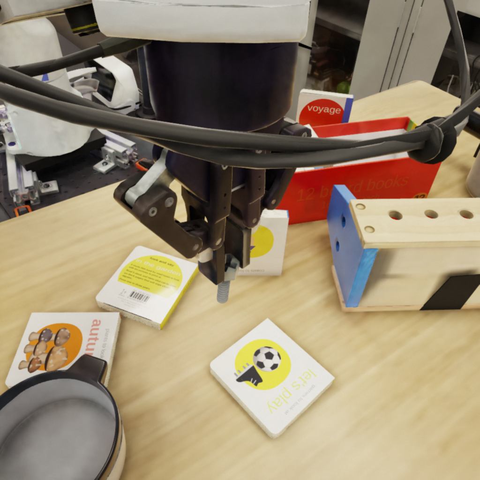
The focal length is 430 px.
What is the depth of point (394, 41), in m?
1.463
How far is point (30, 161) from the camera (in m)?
0.839
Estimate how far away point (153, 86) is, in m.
0.205
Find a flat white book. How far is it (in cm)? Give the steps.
Pixel: (144, 271)
Opposite edges: (114, 273), (181, 297)
Size in pixels = √((181 - 114)² + (297 - 273)²) = 71 px
Real size ≈ 9.2 cm
Distance = focal length × real size / size in pixels = 430 × 9.2 / 71 = 55.7 cm
